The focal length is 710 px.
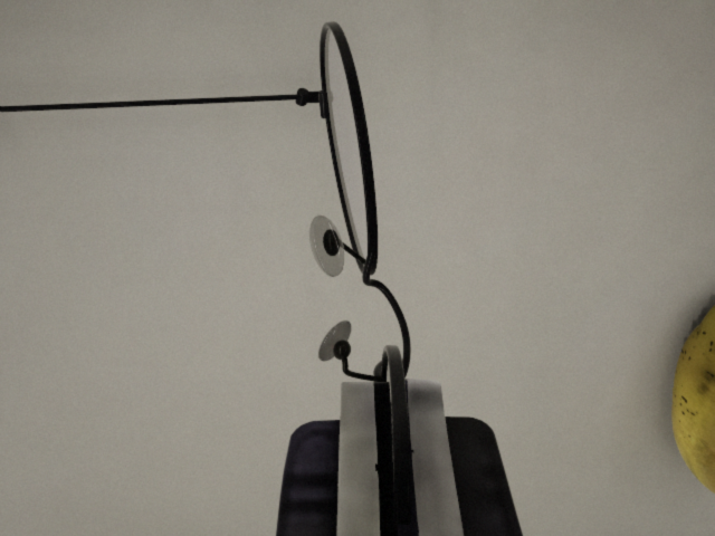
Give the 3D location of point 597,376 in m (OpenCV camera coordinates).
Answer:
(0.112, 0.051, 0.330)

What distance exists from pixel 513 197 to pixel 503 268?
32 mm

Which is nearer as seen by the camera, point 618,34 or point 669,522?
point 618,34

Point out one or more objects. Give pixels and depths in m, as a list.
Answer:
- black wire framed glasses [342, 94]: 0.135 m

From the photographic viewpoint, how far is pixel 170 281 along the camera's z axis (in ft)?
0.769

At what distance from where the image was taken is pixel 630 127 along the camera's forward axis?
9.67 inches

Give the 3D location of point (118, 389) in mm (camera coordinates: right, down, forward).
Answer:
(-87, 44, 257)

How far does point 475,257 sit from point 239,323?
0.090m

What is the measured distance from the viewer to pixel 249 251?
0.235 m

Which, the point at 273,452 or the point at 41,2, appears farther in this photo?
the point at 273,452

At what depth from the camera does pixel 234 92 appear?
20.0 cm

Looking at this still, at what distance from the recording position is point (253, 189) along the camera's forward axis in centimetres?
22.1

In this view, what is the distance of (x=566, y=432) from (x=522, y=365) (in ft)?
0.216

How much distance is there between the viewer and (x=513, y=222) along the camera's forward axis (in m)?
0.258

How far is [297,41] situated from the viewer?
7.73 inches

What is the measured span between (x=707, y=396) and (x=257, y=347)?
0.203 metres

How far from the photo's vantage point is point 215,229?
0.227 meters

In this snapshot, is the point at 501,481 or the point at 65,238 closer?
the point at 501,481
